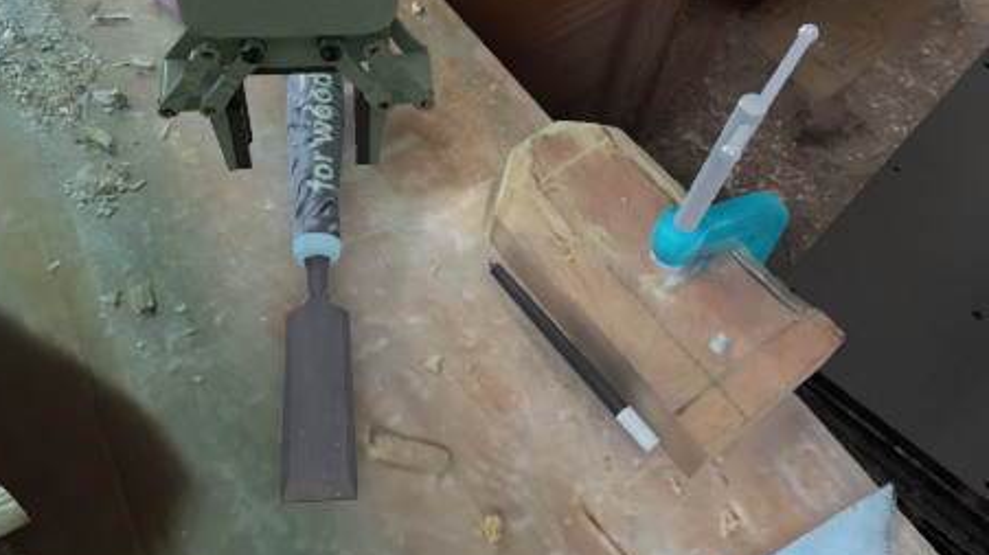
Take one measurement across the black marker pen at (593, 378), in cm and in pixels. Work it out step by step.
Real size ~ 13.0 cm
Edges: (489, 261), (654, 447)
Size in the image = sqrt((654 - 489)**2 + (447 - 261)**2) = 249 px
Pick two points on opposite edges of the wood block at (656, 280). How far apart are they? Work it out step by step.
Real size ~ 19.2 cm
Edges: (532, 136), (769, 410)
Size in the image = sqrt((769 - 532)**2 + (410 - 136)**2) = 362 px
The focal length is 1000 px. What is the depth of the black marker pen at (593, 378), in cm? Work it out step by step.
Depth = focal length * real size / size in the image = 1000 * 13.0 / 249 = 52.2 cm
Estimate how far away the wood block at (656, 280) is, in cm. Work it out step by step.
Depth = focal length * real size / size in the image = 1000 * 19.2 / 362 = 53.0 cm
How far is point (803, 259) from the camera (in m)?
1.080
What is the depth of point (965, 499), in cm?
97.2
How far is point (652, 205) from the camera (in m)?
0.545
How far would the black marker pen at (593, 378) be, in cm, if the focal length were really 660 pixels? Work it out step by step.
Depth = focal length * real size / size in the image = 660 * 13.0 / 249 = 34.5 cm
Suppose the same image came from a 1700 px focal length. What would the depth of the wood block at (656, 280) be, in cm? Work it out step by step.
Depth = focal length * real size / size in the image = 1700 * 19.2 / 362 = 90.2 cm
